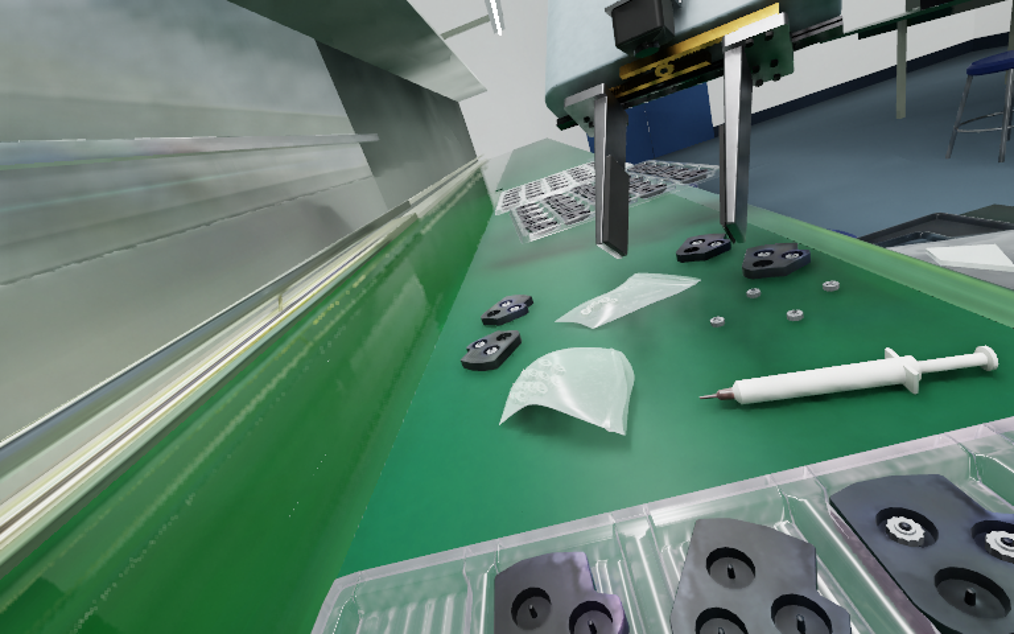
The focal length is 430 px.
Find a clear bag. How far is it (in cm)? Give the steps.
Location: (630, 295)
Endpoints: (564, 322), (675, 275)
Size in the image = √((675 − 564)² + (322 − 275)²) = 121 px
Real size ≈ 9.5 cm
Depth = focal length × real size ÷ size in the image = 430 × 9.5 ÷ 121 = 33.8 cm
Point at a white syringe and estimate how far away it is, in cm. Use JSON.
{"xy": [894, 374], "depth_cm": 17.9}
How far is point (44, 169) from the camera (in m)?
0.46
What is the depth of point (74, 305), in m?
0.45
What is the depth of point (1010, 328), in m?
0.19
